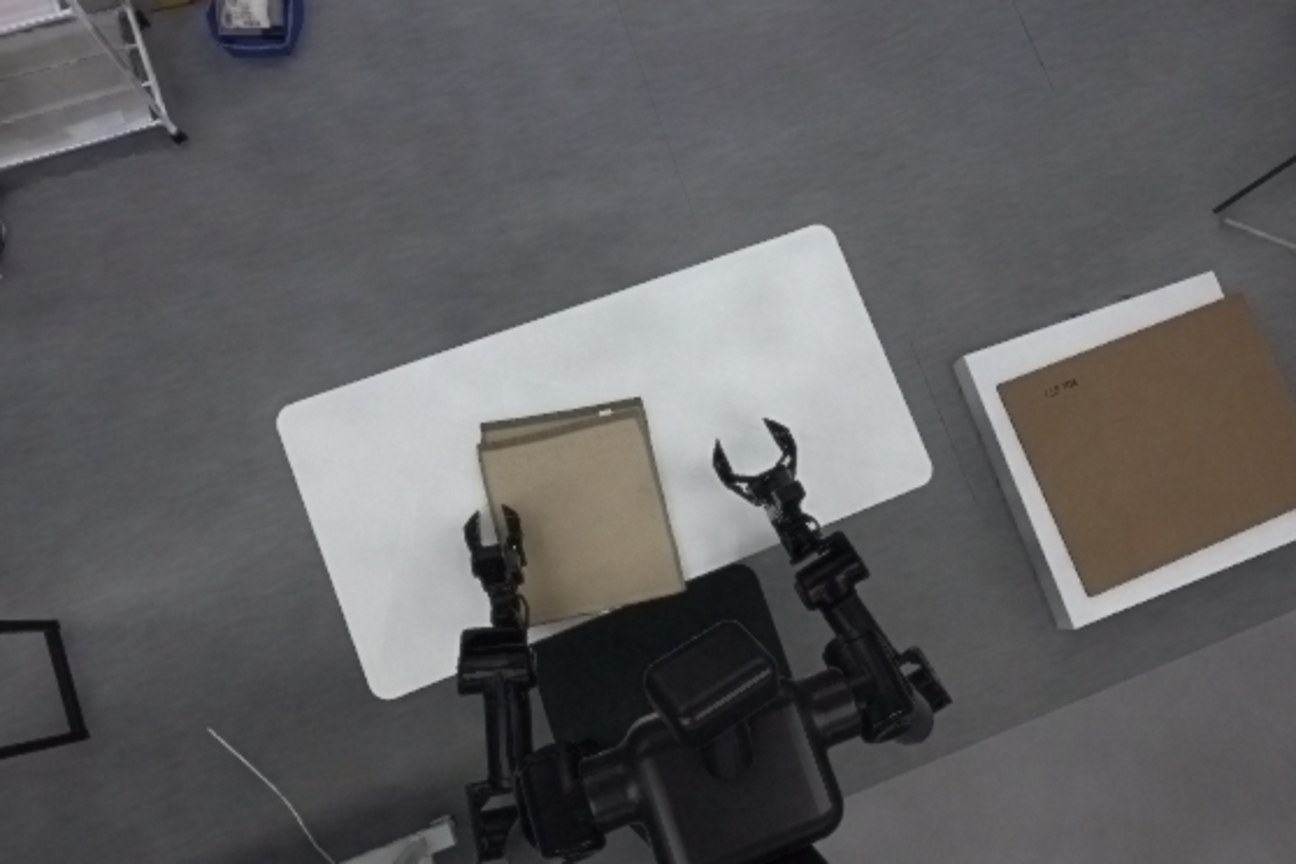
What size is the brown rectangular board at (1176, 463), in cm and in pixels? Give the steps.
Real size ≈ 67.8 cm
Edges: (1121, 336), (1212, 545)
Size in the image = sqrt((1212 - 1121)^2 + (545 - 336)^2) = 228 px
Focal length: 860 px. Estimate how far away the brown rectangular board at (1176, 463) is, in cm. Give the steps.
Depth = focal length * real size / size in the image = 860 * 67.8 / 228 = 255.7 cm
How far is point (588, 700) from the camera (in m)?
2.110
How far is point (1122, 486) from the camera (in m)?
2.566
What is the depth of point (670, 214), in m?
2.654
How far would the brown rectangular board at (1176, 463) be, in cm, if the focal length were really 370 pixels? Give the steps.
Depth = focal length * real size / size in the image = 370 * 67.8 / 228 = 110.0 cm
